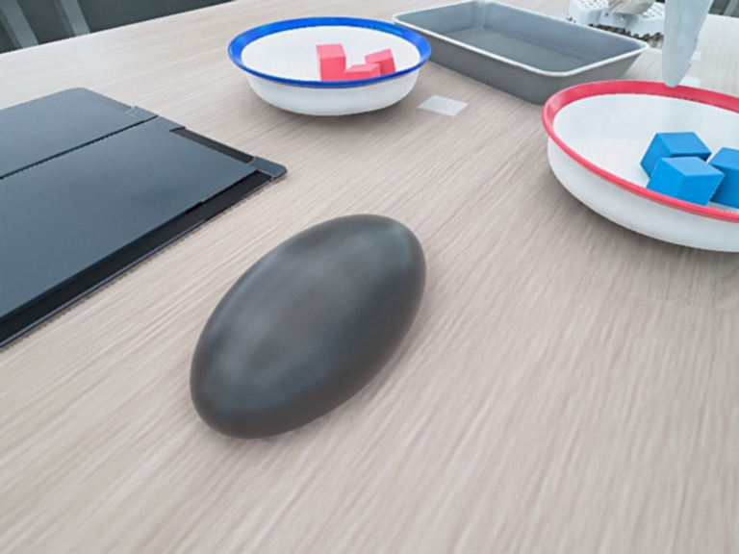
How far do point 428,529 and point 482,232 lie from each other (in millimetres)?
134

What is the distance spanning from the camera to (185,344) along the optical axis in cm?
15.3

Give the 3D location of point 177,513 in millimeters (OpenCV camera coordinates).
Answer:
(-53, 65, 113)

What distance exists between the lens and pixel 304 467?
0.122 m

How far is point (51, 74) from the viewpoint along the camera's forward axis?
340 millimetres

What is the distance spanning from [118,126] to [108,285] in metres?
0.145

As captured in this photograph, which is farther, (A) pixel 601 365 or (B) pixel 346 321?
(A) pixel 601 365

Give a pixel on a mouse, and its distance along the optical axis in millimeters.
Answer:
(358,309), 129 millimeters

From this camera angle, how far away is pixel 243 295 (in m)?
0.128

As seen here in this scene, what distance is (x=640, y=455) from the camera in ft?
0.415

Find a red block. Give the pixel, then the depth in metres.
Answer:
[390,66], 0.295 metres

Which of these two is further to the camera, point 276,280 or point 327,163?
point 327,163

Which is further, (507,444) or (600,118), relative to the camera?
(600,118)

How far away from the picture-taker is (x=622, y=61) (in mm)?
324

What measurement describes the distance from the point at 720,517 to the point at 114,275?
0.225 m

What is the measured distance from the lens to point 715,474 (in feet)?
0.403

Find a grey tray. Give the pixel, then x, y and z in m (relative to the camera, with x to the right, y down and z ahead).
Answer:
[616,49], at (0.214, -0.197, 0.356)

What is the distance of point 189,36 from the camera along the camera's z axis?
1.376ft

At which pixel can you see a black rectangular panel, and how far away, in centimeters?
(118, 171), 22.6 centimeters

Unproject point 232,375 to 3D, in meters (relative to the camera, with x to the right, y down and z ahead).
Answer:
(-0.039, 0.028, 0.117)

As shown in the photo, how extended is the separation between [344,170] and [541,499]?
0.615ft

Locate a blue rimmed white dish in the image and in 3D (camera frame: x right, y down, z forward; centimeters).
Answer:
(261,50), at (-8.3, -17.4, 31.5)
